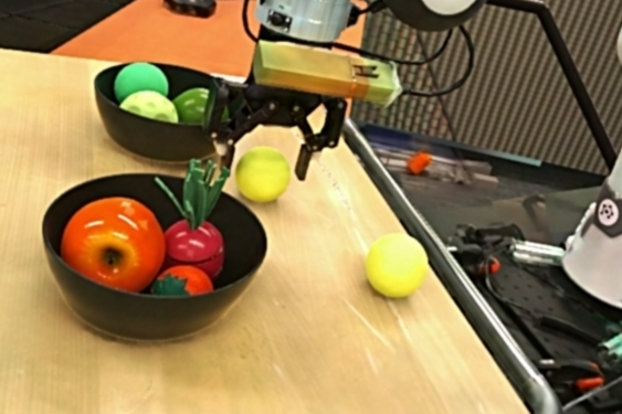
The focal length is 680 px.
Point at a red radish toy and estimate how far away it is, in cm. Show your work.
Location: (200, 236)
Opposite edges: (187, 261), (193, 159)
Span in pixels = √((193 − 187)² + (261 − 159)²) = 102 px
Actual span ≈ 8.3 cm
Depth = focal length × actual span / span in pixels = 680 × 8.3 / 102 = 55.3 cm
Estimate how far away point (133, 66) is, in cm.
78.6
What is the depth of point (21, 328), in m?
0.492
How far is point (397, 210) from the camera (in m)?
0.879
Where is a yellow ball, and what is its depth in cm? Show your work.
Location: (385, 266)
Opposite edges: (365, 265), (427, 265)
Span in pixels = 427 − 365 = 62 px
Actual span ≈ 5.8 cm
Depth = focal length × actual span / span in pixels = 680 × 5.8 / 62 = 63.6 cm
